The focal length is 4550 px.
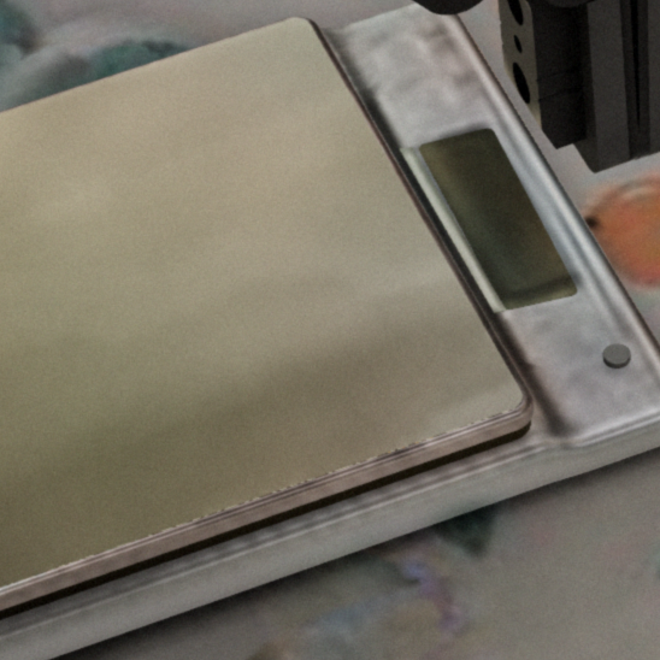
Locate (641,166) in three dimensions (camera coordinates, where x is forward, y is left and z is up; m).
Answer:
(0.751, -0.051, 0.027)

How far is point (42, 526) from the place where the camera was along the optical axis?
68.6 cm

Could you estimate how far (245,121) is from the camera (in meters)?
0.742

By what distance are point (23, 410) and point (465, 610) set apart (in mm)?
75

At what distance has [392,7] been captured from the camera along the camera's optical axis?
78.1 cm

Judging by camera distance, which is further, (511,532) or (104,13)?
(104,13)

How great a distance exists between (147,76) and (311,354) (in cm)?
6.9

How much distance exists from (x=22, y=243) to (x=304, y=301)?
4.8cm

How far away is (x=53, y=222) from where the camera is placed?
73.0 cm

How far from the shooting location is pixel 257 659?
687 millimetres

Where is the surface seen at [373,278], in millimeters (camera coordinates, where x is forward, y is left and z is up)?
(716, -7, 8)

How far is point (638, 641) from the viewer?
683 mm

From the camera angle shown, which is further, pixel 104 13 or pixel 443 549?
pixel 104 13

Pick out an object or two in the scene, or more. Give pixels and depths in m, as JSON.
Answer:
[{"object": "silver scale", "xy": [333, 378], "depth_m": 0.702}]

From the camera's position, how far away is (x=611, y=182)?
0.749m

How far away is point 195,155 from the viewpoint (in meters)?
0.737

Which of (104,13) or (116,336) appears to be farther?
(104,13)
